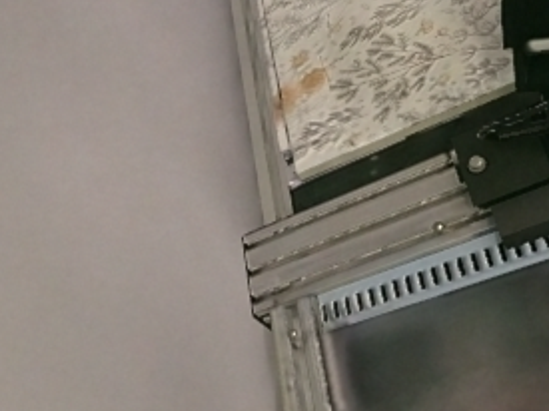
Prompt: From the camera's point of view, is the spot at pixel (516, 278) or the spot at pixel (452, 62) farther away?
Response: The spot at pixel (452, 62)

Prompt: How far away from the viewer does the spot at pixel (94, 66) sit?
Response: 0.573 m

Prompt: What margin of depth does the spot at pixel (488, 102) have over the spot at pixel (50, 50)?
Response: 0.158 m

